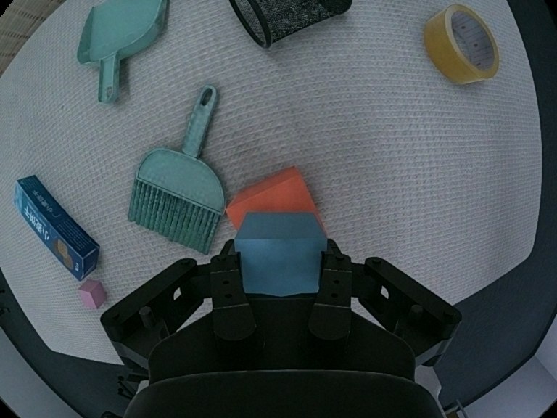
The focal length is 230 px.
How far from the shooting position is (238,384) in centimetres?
2.5

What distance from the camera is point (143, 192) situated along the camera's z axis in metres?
0.253

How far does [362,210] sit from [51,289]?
628 mm

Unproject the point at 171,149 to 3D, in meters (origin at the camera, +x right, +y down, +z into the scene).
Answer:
(-0.120, -0.066, 0.236)

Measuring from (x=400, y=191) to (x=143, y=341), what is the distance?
28.6 cm

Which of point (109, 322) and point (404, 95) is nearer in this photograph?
point (109, 322)

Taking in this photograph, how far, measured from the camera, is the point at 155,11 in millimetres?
191

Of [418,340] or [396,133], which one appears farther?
[396,133]

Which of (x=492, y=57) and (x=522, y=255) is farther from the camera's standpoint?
(x=522, y=255)

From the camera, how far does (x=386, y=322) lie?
0.090m

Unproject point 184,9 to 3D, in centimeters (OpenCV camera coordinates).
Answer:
(-11.6, -24.5, 19.5)

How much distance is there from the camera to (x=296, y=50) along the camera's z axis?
0.215 meters

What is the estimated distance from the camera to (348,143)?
9.61 inches

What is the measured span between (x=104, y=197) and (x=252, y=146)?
219 millimetres

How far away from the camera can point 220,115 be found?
9.28 inches

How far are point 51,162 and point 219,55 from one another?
1.041ft

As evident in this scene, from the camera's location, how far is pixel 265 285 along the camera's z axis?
0.130 metres
